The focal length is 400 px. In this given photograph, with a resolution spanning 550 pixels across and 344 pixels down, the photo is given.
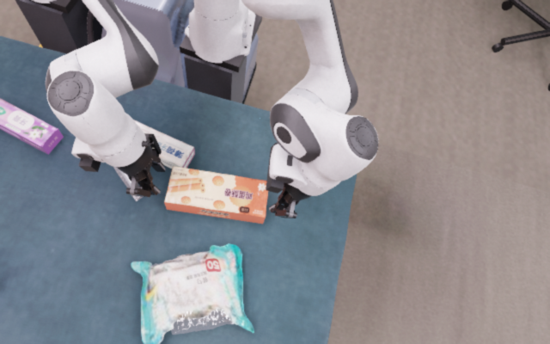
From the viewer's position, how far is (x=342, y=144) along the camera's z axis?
613mm

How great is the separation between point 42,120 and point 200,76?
42.9cm

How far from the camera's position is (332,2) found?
61.1cm

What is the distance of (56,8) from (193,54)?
0.403 meters

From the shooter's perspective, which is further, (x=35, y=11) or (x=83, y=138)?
(x=35, y=11)

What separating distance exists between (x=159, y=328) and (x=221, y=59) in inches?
26.87

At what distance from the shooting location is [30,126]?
0.927 meters

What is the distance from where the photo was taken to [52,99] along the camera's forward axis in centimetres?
58.9

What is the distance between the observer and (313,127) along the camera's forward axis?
63.4 cm

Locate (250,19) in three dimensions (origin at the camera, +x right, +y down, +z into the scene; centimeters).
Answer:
(-7.0, -43.8, 116.0)

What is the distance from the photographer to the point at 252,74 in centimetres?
179.1

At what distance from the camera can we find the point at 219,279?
0.842 metres

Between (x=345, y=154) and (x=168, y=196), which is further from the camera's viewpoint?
(x=168, y=196)

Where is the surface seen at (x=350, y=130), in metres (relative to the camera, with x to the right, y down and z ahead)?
(0.114, -0.063, 0.613)

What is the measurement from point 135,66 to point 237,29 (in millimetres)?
436

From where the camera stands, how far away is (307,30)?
647mm

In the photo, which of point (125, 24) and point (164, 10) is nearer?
point (125, 24)
